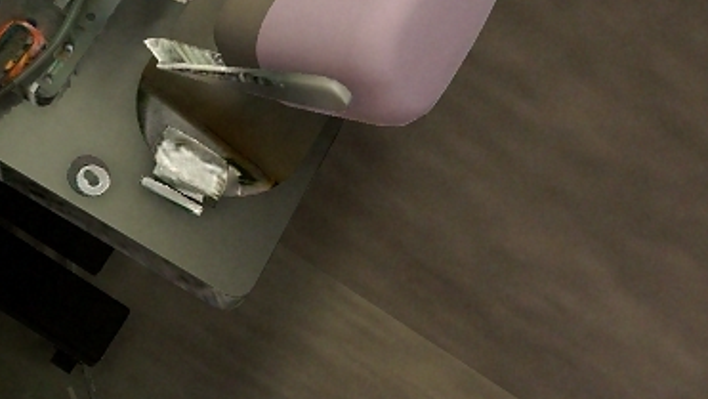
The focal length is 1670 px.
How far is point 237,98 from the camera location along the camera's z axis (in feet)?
3.37

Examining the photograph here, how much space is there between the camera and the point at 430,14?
2.822 feet

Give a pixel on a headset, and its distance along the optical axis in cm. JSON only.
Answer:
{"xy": [390, 33], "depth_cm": 84.0}

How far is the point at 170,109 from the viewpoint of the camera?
1.01 m

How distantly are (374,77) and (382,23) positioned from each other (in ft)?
0.09

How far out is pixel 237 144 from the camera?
101.5 cm

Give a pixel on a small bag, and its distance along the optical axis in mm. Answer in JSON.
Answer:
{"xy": [176, 163], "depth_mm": 987}

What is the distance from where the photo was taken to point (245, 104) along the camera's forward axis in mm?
1026

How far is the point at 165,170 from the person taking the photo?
0.98 metres

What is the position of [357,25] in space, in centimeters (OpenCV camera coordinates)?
(0.2, -8.8, 84.1)

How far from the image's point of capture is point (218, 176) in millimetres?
996

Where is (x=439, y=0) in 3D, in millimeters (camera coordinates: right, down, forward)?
(45, -103, 865)

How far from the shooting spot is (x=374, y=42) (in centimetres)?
84.0
